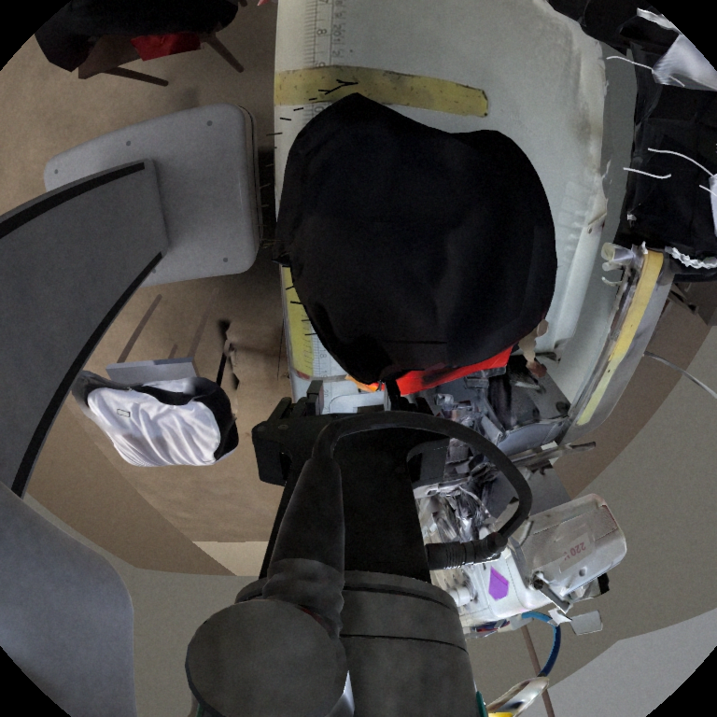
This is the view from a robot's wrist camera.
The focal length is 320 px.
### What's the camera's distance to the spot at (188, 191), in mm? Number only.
528

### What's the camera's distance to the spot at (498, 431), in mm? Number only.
257

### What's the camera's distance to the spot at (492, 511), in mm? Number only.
255

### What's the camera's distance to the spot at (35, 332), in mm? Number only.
210

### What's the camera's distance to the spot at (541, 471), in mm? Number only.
284

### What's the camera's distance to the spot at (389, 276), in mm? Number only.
124

